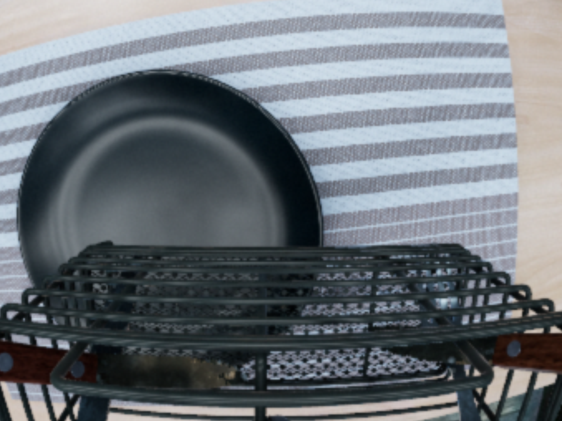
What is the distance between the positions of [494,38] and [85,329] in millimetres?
310

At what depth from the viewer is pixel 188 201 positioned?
0.270m

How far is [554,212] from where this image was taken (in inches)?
11.54

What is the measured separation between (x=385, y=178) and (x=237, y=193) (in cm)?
10.1

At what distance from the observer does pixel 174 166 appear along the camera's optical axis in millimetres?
265

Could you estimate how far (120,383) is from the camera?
140 millimetres

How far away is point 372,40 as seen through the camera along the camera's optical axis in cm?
26.3

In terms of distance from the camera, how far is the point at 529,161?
0.285m

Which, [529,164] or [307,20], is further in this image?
[529,164]

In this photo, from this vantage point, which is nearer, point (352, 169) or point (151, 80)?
point (151, 80)

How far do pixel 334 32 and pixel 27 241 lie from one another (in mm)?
257

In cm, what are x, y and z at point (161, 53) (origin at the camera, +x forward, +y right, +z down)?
(26.1, -8.0, -10.6)

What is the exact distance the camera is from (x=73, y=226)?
270 mm

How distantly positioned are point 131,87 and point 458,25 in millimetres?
229

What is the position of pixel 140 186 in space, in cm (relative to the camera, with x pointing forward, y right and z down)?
(26.7, -9.3, -1.6)

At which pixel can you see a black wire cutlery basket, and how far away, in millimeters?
[136,395], 85 millimeters

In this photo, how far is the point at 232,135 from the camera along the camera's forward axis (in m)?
0.259

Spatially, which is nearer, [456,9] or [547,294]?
[456,9]
